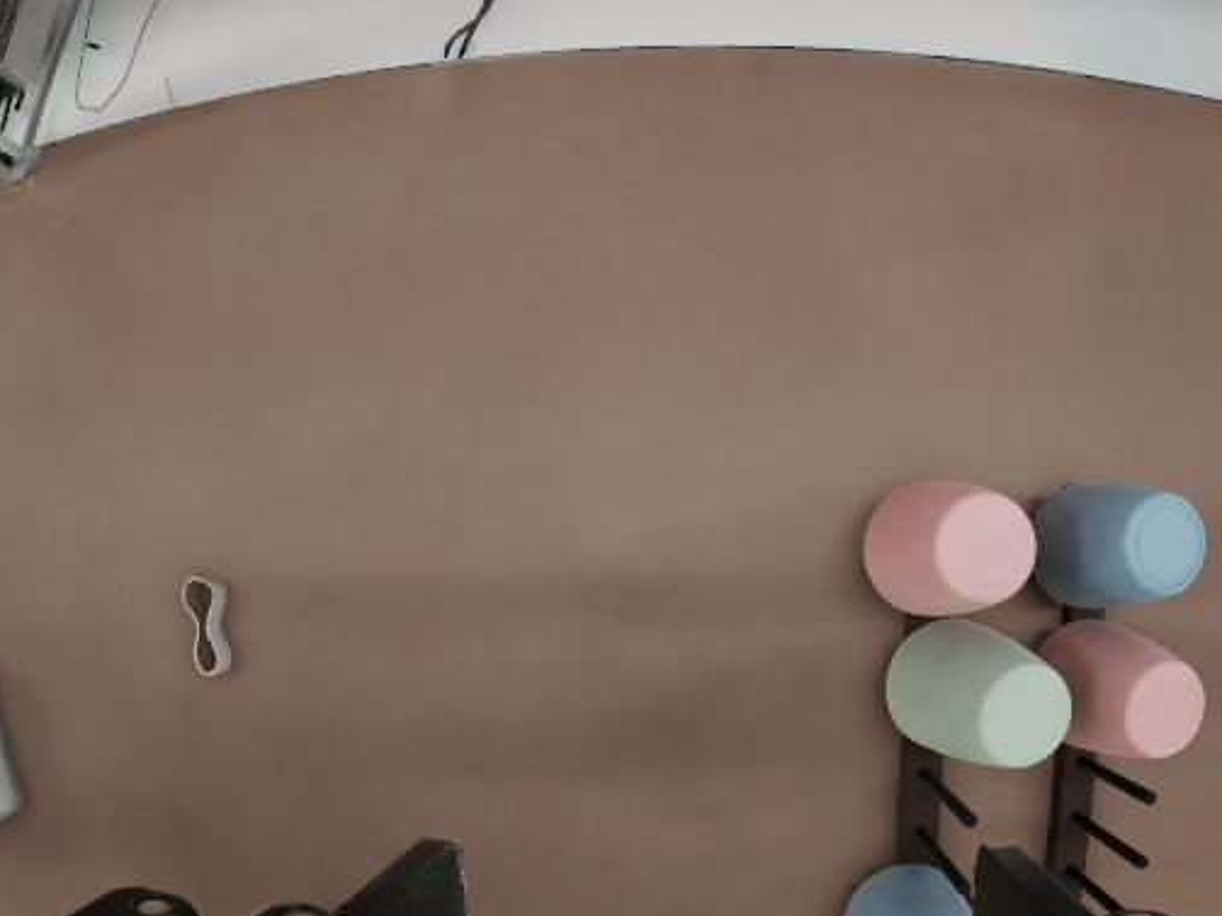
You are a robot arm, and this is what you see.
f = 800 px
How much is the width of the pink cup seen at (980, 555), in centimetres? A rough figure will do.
7

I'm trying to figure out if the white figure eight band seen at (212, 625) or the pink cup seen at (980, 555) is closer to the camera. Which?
pink cup

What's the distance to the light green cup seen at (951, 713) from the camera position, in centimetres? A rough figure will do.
38

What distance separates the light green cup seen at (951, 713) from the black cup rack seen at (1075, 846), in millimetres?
188

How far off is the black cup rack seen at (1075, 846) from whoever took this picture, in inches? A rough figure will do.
18

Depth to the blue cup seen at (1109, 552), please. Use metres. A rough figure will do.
0.38

